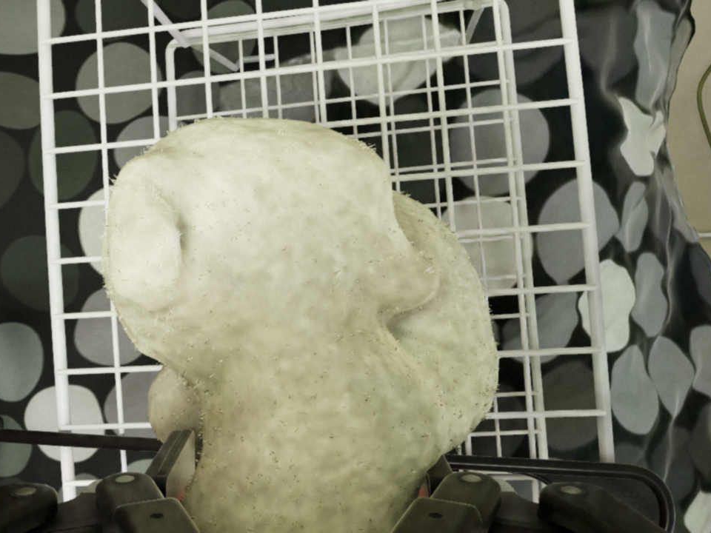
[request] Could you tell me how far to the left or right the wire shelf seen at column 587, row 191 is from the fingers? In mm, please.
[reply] Right 122 millimetres
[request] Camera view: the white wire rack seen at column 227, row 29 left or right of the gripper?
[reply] Left
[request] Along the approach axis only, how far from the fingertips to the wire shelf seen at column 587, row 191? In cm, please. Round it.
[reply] About 12 centimetres
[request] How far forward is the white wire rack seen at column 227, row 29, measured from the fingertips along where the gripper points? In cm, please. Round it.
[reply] About 33 centimetres
